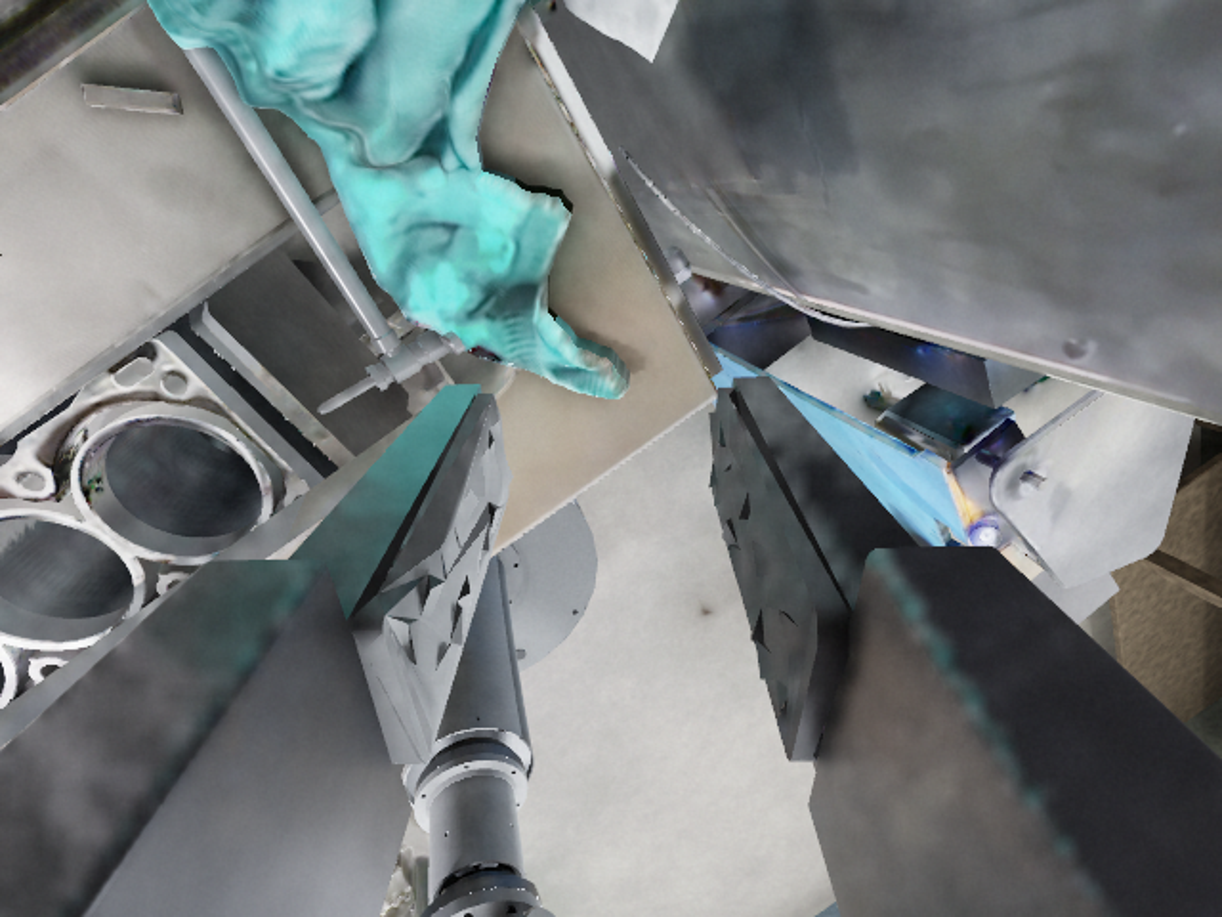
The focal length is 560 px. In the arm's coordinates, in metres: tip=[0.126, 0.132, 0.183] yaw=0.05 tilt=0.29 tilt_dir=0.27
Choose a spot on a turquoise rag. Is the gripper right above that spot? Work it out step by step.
Turquoise rag: pixel (401, 92)
Where the gripper would land: (484, 269)
Gap right in the image: about -0.022 m
Gap up in the image: about 0.062 m
Image right, in the arm's axes = (cos(yaw), sin(yaw)) = (cos(0.05), sin(0.05)) = (0.999, 0.050)
Image up, in the arm's axes = (-sin(yaw), cos(yaw)) = (-0.050, 0.999)
Move = gap right * image right + gap up * image up = -0.022 * (0.999, 0.050) + 0.062 * (-0.050, 0.999) = (-0.025, 0.061) m
New position = tip + move = (0.126, 0.132) + (-0.025, 0.061) = (0.101, 0.193) m
Length of the move = sqrt((-0.025)^2 + 0.061^2) = 0.066 m
Lined up (within 0.02 m)? 0.066 >= 0.02, so no
